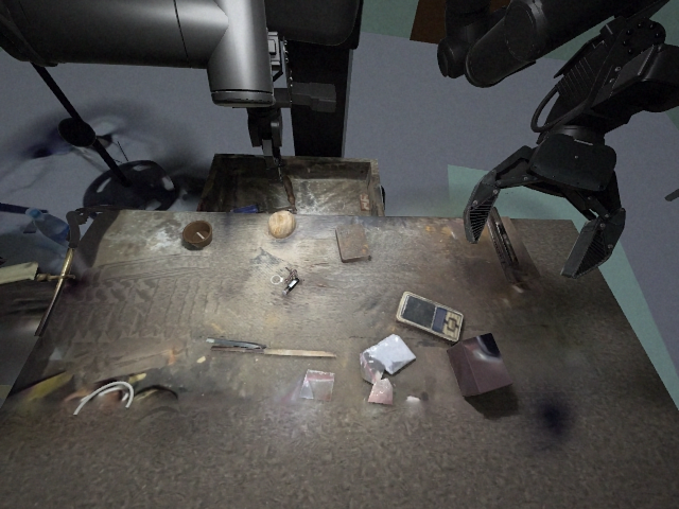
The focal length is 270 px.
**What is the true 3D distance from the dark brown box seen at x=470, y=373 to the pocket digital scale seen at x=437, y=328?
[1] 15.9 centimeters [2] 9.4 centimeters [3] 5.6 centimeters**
2

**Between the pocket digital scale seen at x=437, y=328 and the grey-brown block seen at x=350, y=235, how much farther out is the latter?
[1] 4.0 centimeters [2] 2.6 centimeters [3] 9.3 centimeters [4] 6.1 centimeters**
3

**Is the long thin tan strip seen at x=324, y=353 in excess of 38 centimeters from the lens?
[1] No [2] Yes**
2

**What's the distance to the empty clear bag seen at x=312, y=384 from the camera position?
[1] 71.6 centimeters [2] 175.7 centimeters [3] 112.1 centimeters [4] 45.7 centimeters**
4

